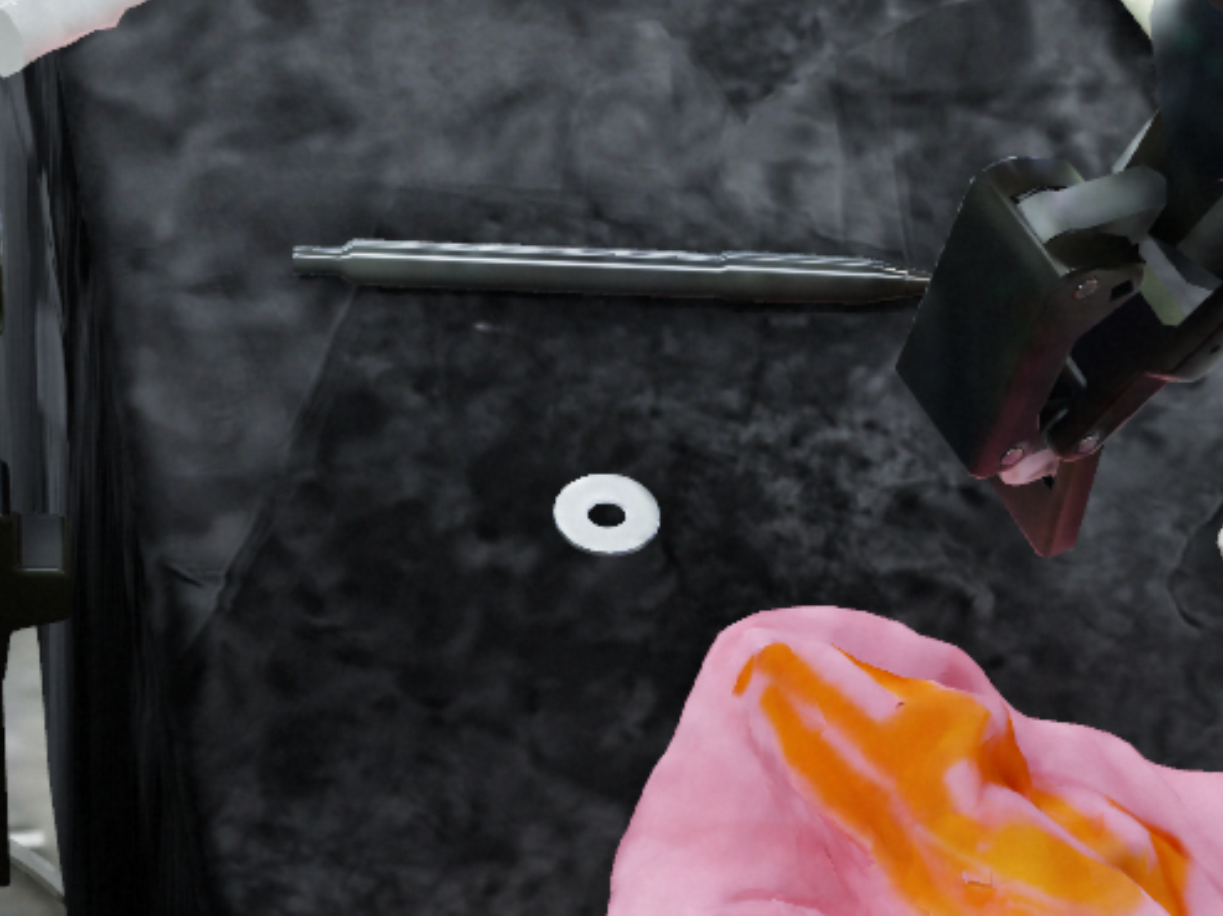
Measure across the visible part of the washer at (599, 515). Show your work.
True size: about 2.3 cm
Endpoints: (553, 515), (659, 515)
Size in the image = 659 - 553 = 106 px
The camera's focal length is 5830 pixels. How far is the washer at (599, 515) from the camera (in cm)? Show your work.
Distance from the camera = focal length * true size / size in the image = 5830 * 2.3 / 106 = 126.5 cm
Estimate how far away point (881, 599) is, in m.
1.22
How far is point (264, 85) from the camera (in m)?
1.33
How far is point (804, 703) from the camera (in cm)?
112.4
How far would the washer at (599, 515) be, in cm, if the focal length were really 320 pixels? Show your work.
Distance from the camera = focal length * true size / size in the image = 320 * 2.3 / 106 = 6.9 cm
